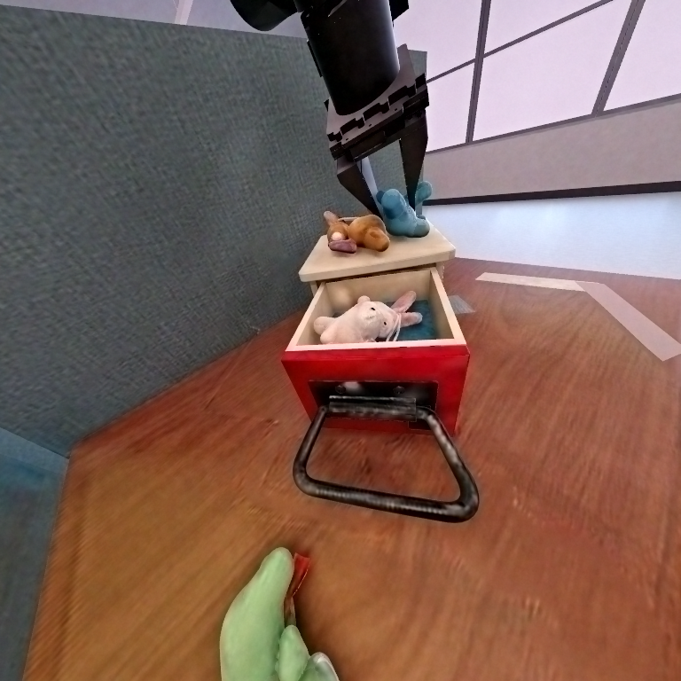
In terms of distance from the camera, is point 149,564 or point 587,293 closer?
point 149,564

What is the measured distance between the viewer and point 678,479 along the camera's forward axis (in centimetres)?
12.7

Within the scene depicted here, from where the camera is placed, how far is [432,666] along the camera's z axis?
0.316ft

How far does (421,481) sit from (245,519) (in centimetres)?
12.5

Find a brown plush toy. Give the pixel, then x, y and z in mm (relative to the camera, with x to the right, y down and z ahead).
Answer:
[368,234], at (28, -105, 218)

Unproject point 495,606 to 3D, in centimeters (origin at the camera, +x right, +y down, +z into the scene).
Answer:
(7.4, 12.8, 10.5)

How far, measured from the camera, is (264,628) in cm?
9.8

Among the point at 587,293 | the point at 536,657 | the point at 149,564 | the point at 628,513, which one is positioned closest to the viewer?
the point at 536,657

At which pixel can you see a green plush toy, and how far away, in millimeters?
(264, 620), 99 millimeters

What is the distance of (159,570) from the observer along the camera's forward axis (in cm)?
14.0

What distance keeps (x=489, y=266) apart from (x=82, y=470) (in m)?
0.579

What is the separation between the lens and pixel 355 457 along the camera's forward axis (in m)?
0.171

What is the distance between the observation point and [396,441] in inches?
6.88

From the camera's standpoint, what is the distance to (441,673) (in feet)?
0.310

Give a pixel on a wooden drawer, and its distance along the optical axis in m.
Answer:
[418,404], 0.147 m

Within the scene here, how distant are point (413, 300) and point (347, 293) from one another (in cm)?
6.9

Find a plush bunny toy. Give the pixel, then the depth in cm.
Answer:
(374, 325), 17.9 cm

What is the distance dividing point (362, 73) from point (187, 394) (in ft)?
1.132

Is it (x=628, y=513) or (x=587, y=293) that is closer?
(x=628, y=513)

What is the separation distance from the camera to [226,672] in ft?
0.297

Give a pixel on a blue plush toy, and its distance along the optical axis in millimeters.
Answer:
(394, 219), 224 millimeters

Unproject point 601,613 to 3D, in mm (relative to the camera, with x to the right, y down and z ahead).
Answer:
(117, 122, 98)
